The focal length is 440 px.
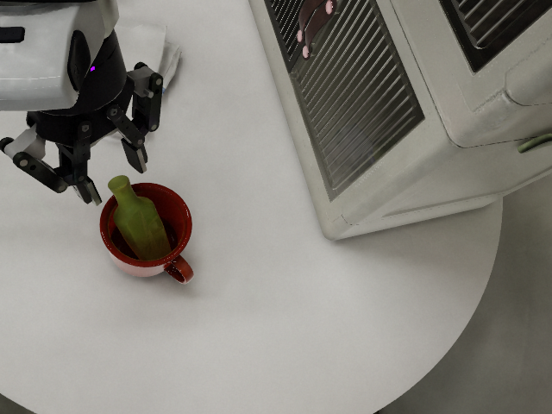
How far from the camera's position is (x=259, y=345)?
1.728 feet

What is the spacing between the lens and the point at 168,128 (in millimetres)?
592

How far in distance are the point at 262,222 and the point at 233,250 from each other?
0.056 metres

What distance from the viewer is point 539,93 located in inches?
11.83

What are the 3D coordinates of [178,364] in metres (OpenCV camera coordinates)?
(-0.108, 0.174, 0.493)

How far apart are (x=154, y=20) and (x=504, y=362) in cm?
82.0

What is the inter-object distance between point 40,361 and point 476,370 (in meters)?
0.769

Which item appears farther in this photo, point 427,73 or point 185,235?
point 185,235

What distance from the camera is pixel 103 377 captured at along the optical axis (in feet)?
1.530

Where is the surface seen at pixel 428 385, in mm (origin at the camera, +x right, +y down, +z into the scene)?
(344, 402, 1005)

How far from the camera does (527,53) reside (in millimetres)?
293

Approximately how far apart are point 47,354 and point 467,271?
1.826 ft

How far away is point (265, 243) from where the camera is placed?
575mm

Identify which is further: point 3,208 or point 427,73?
point 3,208

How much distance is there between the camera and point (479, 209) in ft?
2.317

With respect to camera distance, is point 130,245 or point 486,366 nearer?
point 130,245

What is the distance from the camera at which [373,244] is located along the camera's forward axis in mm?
624
